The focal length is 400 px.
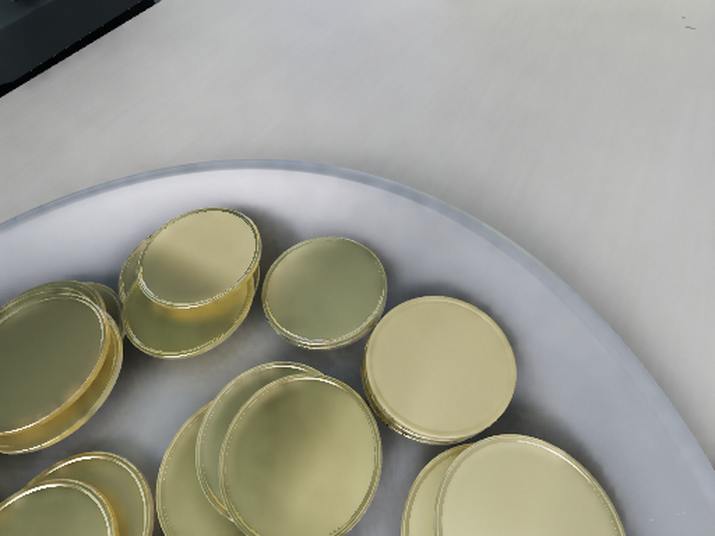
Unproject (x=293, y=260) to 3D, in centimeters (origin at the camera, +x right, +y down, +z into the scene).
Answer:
(-1.8, -0.2, 11.3)

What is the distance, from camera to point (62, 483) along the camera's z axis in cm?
8.4

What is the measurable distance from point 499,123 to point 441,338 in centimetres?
9.6

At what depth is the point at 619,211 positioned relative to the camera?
12.3 centimetres

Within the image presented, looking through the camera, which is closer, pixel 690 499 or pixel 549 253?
pixel 690 499

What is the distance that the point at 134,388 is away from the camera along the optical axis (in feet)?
0.326

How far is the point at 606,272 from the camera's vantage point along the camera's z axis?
11.1 centimetres

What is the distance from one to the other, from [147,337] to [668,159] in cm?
16.9

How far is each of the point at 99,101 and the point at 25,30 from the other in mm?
49

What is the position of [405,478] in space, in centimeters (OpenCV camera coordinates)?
(1.0, 4.5, 8.4)

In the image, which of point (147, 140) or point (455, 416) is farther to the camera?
point (147, 140)

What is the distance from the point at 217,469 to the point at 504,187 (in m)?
0.115

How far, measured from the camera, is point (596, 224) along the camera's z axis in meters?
0.121

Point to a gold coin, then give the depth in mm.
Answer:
(212, 416), 90 mm

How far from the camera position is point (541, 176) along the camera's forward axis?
133 mm

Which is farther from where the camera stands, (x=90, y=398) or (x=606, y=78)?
(x=606, y=78)

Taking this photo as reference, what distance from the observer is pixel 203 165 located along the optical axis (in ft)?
0.393

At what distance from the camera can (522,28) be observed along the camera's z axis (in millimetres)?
188
